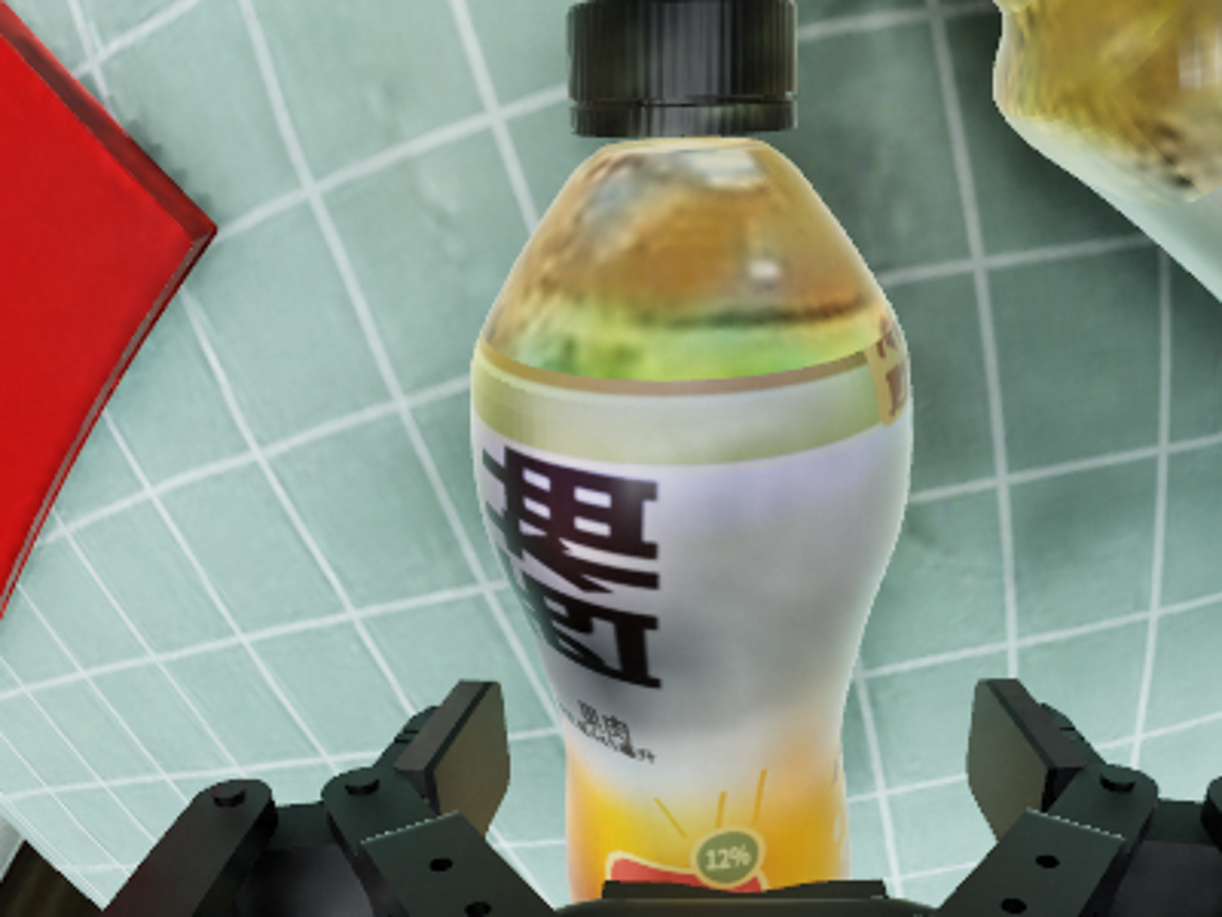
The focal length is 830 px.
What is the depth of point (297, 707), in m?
0.210
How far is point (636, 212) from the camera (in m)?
0.092
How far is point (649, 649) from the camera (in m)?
0.112
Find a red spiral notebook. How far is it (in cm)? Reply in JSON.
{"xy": [53, 255], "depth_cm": 12.1}
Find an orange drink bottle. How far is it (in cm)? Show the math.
Position in the image: (710, 673)
Opposite edges: (486, 529), (906, 501)
Apparent span = sqrt((906 - 486)**2 + (529 - 501)**2) = 421 px
Physical span ~ 5.9 cm
Distance from the camera = focal length * physical span / apparent span = 830 * 5.9 / 421 = 11.6 cm
